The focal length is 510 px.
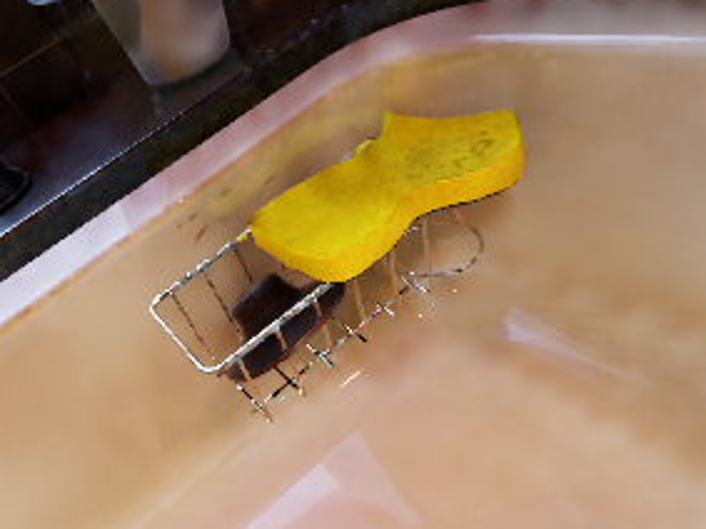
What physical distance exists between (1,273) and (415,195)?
205 millimetres

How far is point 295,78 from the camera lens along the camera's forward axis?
0.301 metres

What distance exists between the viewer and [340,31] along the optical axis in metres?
0.308

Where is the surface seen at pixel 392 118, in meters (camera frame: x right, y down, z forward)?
(0.015, -0.084, 0.315)

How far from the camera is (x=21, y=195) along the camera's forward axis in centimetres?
23.2

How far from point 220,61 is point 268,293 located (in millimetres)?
150

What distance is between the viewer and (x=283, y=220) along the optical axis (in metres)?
0.255

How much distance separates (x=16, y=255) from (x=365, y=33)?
0.774 feet

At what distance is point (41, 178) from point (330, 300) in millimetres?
175

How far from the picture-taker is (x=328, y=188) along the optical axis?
269 mm

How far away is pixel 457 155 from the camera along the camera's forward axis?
0.868ft

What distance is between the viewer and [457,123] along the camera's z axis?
29.1 cm

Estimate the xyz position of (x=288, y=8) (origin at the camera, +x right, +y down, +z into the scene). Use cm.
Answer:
(-4.8, -16.9, 33.8)

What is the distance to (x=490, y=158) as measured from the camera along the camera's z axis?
257 mm
